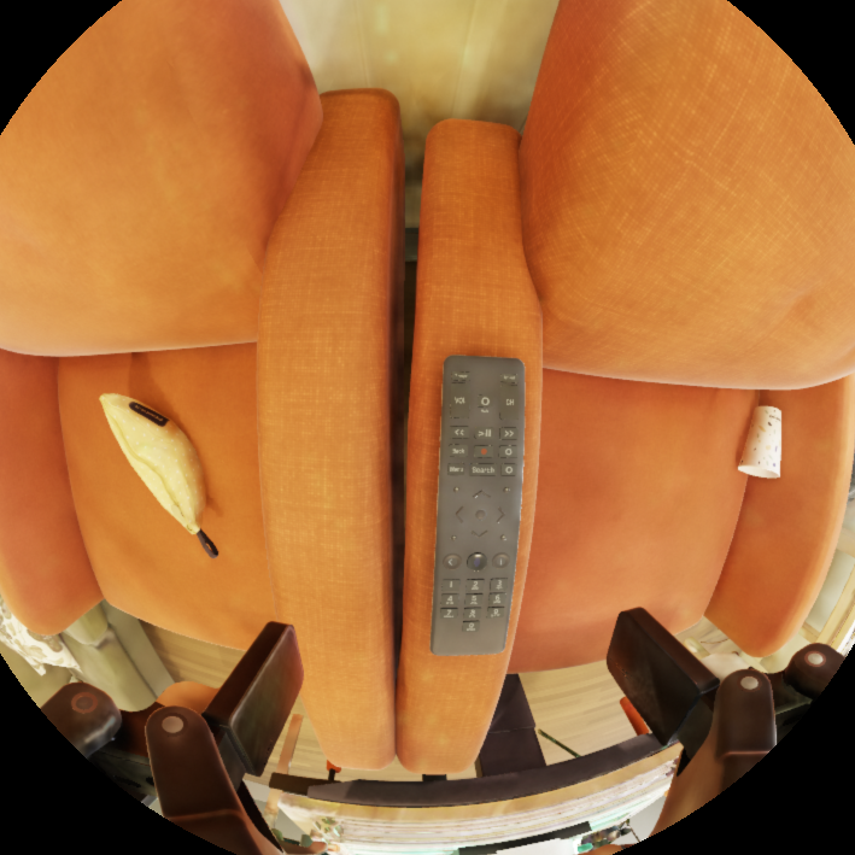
How far do I shift left or right to line up with the gray remote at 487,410? Answer: Looks like 0.023 m right.
can u tell if the surface at 144,455 is left or right of gripper Answer: Left for the surface at 144,455.
Am I closer to the surface at 425,410 or to the surface at 305,216? Answer: The surface at 425,410, it's closer.
How far is the gray remote beyond where the jaws currently end, along the gripper axis? Answer: About 0.091 m along the axis.
